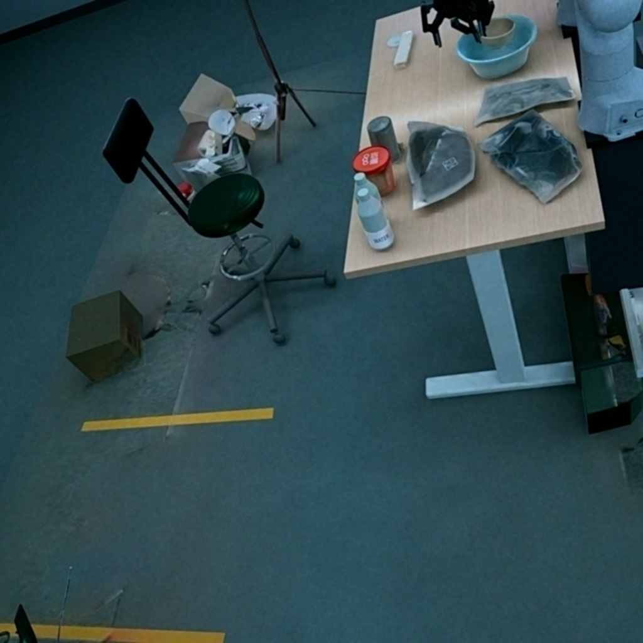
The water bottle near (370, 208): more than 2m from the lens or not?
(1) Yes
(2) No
2
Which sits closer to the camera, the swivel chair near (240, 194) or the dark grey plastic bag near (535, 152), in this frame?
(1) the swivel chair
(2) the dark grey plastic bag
2
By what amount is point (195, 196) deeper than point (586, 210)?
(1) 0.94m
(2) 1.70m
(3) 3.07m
1
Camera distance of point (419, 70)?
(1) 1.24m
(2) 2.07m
2
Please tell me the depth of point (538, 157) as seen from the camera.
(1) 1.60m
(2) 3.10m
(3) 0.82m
1
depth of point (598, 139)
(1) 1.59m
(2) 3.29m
1
